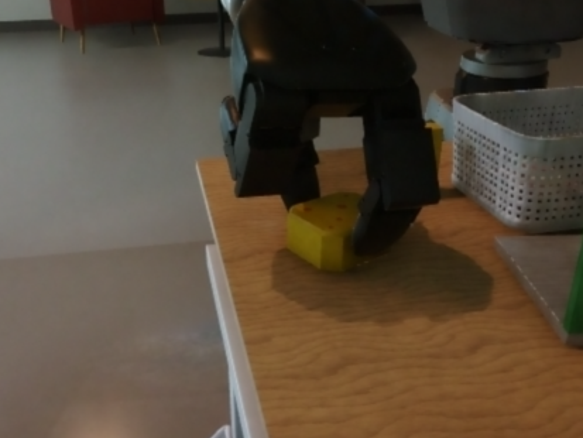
<question>How far back from the lens is the grey basket at (556,149)?</question>
<answer>About 367 mm.</answer>
<question>Looking at this photo, is point (403,175) or point (285,413) farther from where the picture was taken?</question>
<answer>Point (403,175).</answer>
<question>What's the length of the vector from the grey basket at (556,149) to point (285,413)?</question>
<answer>About 221 mm.</answer>
